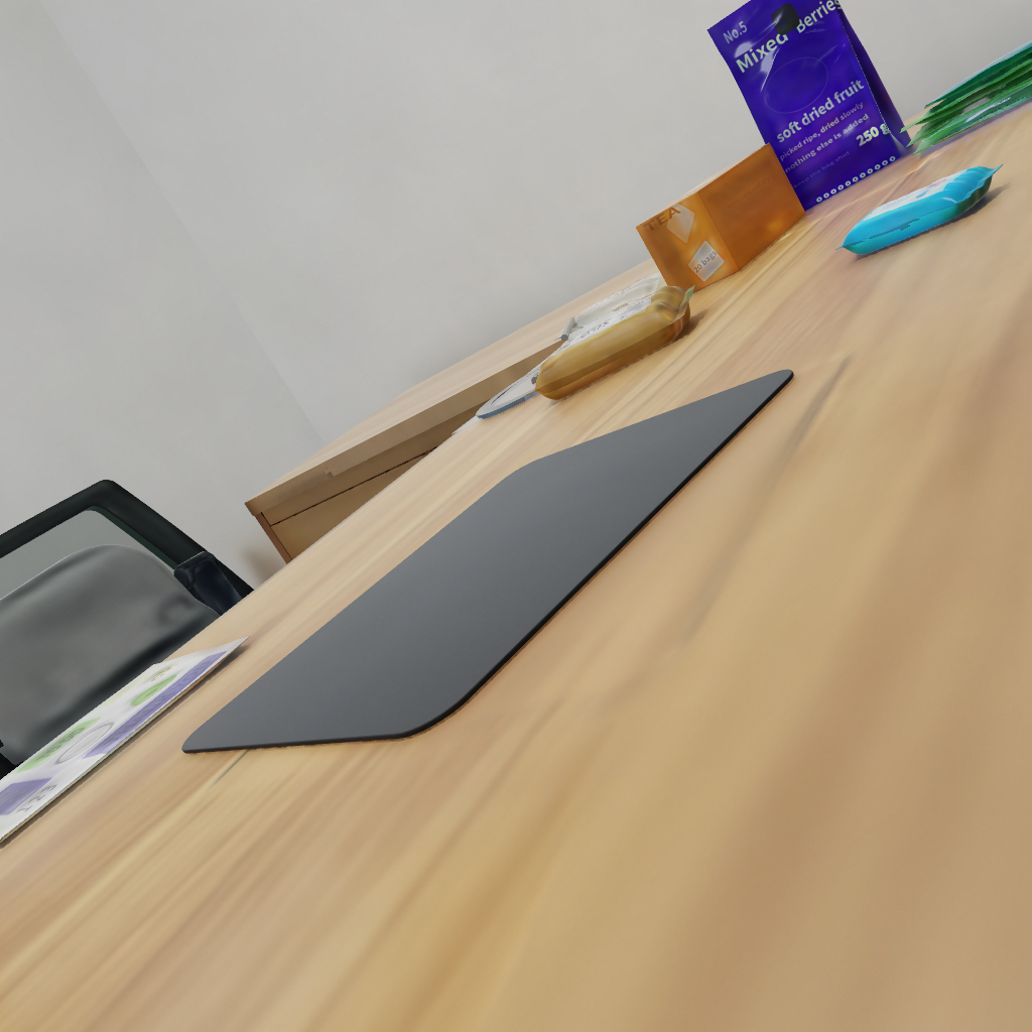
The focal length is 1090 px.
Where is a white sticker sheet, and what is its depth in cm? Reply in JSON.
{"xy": [174, 673], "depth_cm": 63.7}
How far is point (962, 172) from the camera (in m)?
0.613
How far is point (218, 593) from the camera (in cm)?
120.4
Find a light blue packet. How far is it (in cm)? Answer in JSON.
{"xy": [913, 206], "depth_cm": 61.3}
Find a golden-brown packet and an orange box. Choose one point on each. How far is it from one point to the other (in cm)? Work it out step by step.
Golden-brown packet: at (619, 332), depth ≈ 77.7 cm
Orange box: at (698, 233), depth ≈ 91.4 cm
Difference in the image plane ≈ 13.3 cm
Depth difference = 91.4 - 77.7 = 13.7 cm
Distance = sqrt(difference in the image plane^2 + depth difference^2) = sqrt(13.3^2 + 13.7^2) = 19.1 cm
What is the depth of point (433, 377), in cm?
190.0
